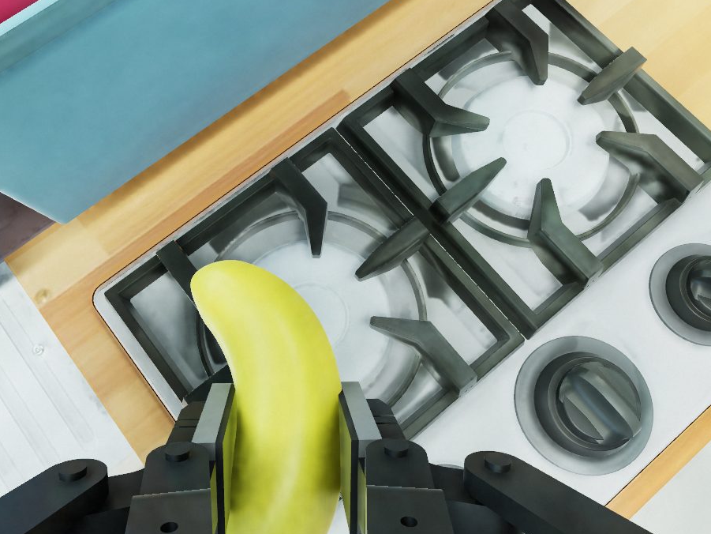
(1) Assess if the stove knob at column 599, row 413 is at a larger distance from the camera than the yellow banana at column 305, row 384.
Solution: yes
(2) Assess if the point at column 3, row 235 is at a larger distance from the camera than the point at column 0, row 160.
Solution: yes
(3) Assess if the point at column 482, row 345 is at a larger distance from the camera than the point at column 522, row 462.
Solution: yes
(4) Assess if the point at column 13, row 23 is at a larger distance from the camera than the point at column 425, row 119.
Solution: no
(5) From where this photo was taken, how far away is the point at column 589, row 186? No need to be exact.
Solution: 28 centimetres
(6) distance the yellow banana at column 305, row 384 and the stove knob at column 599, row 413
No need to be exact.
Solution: 16 centimetres
